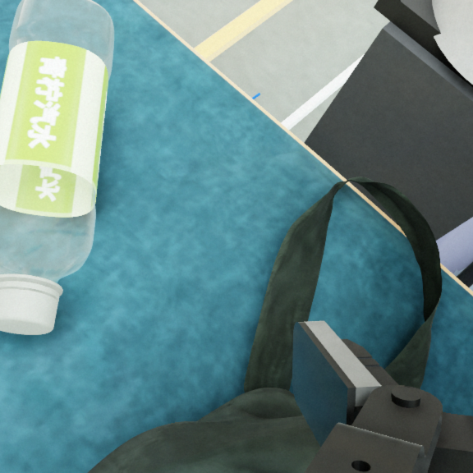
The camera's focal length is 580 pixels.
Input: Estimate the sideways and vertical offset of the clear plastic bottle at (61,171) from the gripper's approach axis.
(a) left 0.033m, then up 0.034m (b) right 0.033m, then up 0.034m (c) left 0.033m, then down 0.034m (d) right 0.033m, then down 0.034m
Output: a
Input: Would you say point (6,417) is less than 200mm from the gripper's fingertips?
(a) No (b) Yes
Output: b
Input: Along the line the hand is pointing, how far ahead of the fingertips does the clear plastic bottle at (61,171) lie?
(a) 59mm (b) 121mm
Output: b
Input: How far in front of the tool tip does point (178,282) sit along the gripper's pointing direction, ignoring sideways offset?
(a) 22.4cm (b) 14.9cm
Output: b
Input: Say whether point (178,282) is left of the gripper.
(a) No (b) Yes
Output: a
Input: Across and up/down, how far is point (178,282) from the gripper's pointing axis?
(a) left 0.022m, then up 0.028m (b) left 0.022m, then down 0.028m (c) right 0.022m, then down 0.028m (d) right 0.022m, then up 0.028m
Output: c
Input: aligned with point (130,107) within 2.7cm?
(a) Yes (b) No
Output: b
